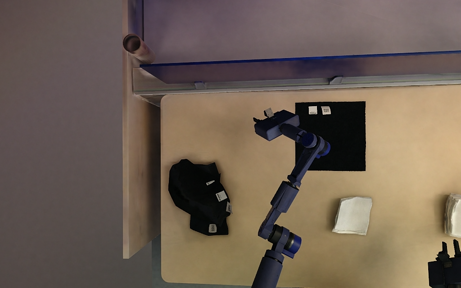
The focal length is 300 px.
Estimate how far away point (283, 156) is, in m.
1.35
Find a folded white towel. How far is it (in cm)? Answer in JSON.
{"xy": [354, 210], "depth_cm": 129.9}
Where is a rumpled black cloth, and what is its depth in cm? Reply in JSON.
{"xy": [208, 225], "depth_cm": 136.6}
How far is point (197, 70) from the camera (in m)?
1.09
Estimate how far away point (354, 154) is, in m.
1.32
